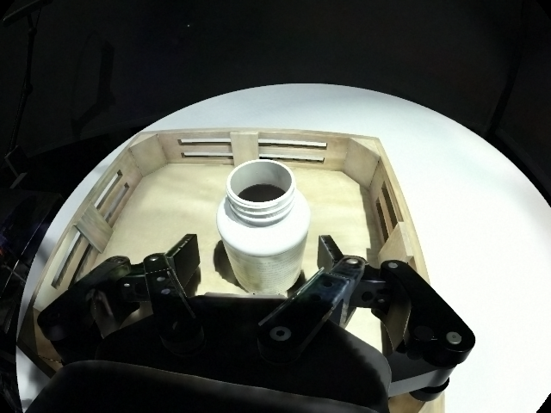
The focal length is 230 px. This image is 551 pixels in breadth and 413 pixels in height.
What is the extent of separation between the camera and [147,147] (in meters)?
0.246

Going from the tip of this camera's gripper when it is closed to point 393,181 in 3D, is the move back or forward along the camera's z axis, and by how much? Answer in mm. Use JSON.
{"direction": "forward", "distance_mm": 31}

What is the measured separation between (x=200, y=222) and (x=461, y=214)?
0.307 meters

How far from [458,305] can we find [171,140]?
35.7 centimetres

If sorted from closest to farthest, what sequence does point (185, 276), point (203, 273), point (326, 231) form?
point (185, 276) → point (203, 273) → point (326, 231)

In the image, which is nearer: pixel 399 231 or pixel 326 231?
pixel 399 231

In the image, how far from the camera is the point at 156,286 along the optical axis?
0.067 m

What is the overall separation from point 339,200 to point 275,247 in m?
0.141

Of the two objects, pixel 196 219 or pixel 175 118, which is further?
pixel 175 118

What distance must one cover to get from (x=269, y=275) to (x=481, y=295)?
0.216m

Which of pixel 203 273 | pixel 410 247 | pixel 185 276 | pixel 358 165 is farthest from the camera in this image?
pixel 358 165

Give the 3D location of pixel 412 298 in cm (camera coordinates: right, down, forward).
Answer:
(4.7, 3.2, 6.5)

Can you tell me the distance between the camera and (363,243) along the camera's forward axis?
199 mm

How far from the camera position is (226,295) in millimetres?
77

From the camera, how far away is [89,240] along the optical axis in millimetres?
169

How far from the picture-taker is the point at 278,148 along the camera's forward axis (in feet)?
0.824

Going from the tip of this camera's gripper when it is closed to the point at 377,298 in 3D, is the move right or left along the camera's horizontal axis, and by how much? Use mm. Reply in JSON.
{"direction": "right", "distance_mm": 57}

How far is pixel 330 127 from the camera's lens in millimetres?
346

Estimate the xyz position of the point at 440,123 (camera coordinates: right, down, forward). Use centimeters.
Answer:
(36.7, -18.5, 39.5)

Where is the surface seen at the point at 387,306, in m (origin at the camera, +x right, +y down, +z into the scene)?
(0.051, 0.046, 0.089)

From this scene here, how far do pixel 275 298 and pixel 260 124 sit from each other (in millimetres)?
322

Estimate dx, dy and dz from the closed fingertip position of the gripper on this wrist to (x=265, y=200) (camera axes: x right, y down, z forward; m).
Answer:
(0.004, -0.029, 0.014)

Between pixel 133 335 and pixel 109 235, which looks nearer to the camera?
pixel 133 335

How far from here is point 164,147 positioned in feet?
0.856

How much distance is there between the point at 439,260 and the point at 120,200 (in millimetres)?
351

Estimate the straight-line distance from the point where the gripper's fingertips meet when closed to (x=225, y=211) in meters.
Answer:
0.038

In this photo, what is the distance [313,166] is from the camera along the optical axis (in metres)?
0.265
